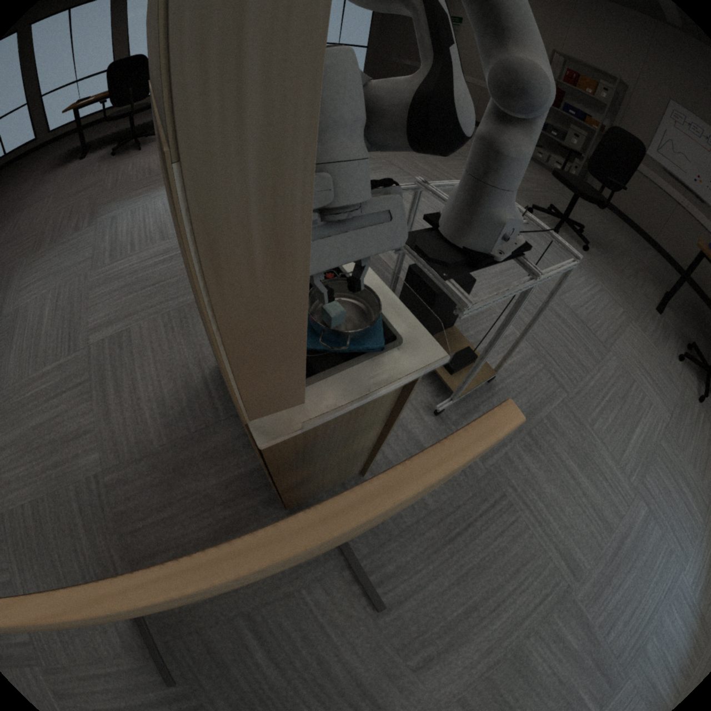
Input: Which of these two is further from the camera: point (275, 629), point (219, 424)?
Output: Point (219, 424).
Input: Who is nearer to the camera, point (651, 472) or point (260, 695)?
Output: Point (260, 695).
Input: Quick check: how far is point (576, 319) from point (260, 695)? (in centimeters)
Output: Around 226.0 cm.
Input: Please compute the straight-line distance between point (275, 629) and point (219, 424). (in centimeters)
Output: Around 69.0 cm.
Input: Point (201, 354) is it farther from camera than point (576, 319)?
Output: No.
